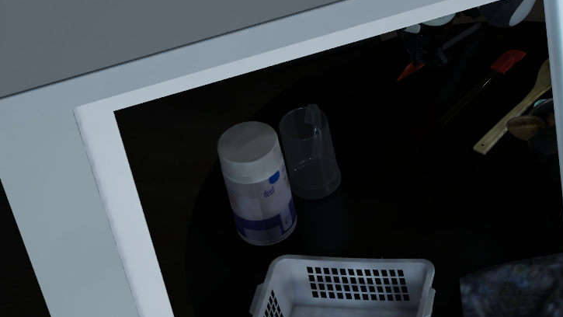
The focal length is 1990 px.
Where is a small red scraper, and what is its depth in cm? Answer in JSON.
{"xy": [501, 64], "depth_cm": 379.5}
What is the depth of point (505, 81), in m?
3.774
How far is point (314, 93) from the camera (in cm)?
381.7
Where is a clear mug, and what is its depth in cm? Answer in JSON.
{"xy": [311, 168], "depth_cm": 355.3}
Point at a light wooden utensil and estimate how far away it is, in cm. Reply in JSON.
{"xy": [542, 87], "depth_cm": 373.9}
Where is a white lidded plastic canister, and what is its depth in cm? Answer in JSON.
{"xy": [246, 145], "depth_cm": 342.8}
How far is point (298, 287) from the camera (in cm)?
339.3
